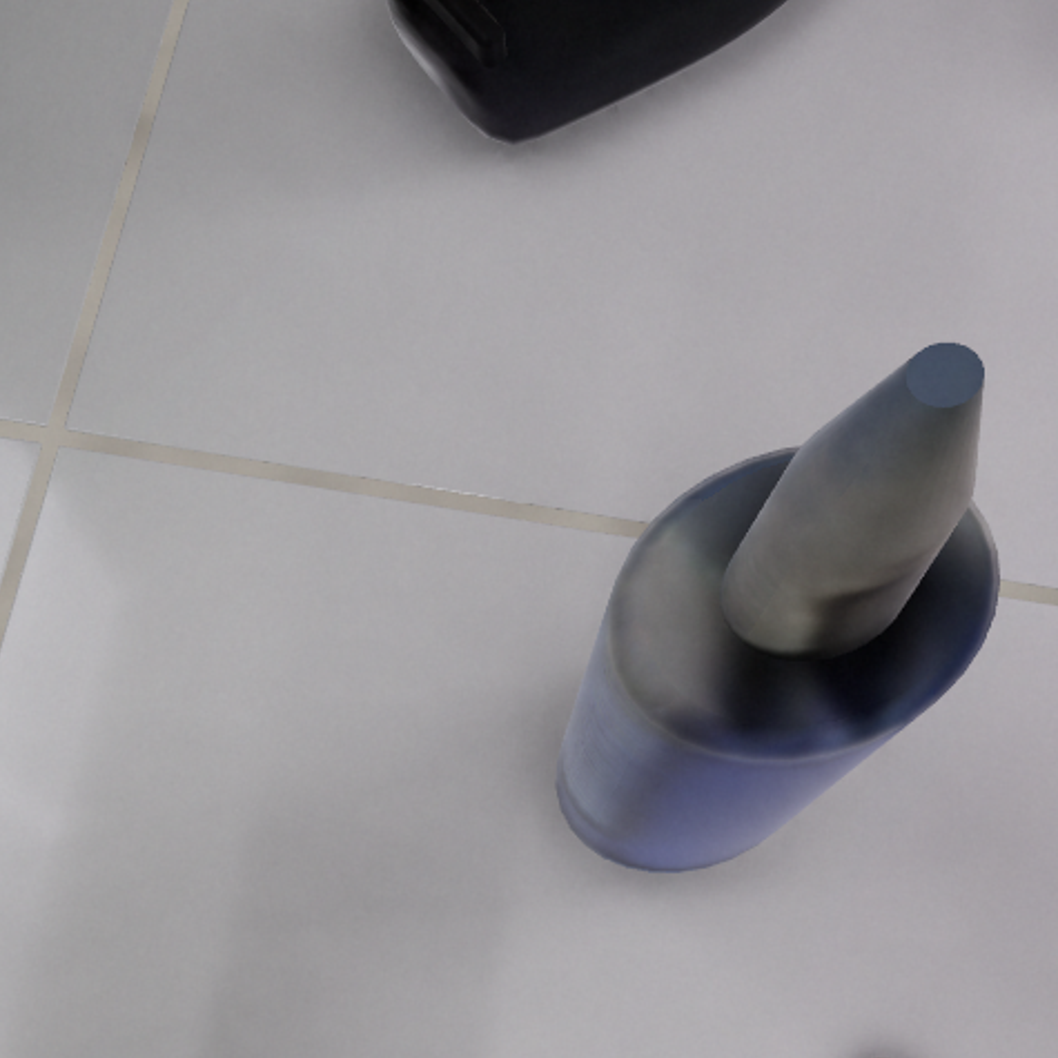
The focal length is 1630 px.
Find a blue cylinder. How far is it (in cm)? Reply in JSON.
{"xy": [898, 582], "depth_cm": 17.4}
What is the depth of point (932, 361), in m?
0.145
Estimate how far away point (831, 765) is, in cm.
20.5
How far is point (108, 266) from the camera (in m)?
0.334
